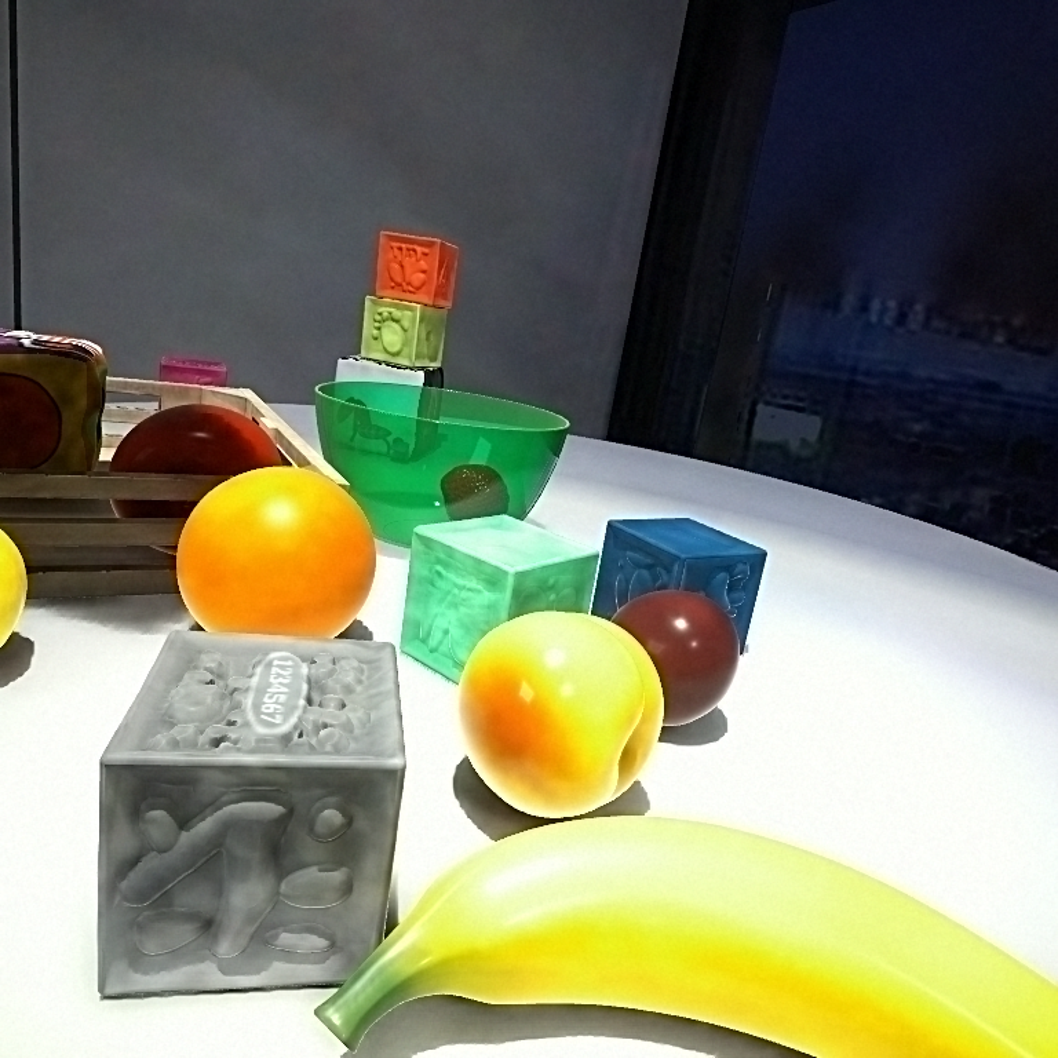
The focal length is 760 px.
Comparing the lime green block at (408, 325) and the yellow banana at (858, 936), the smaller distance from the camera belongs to the yellow banana.
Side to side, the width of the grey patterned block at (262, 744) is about 5.4 centimetres.
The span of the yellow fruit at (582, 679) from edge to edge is 5.9 centimetres.
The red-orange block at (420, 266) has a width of 7.4 centimetres.
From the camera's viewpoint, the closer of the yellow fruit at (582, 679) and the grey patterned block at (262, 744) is the grey patterned block.
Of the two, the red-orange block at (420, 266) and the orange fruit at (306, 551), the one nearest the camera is the orange fruit.
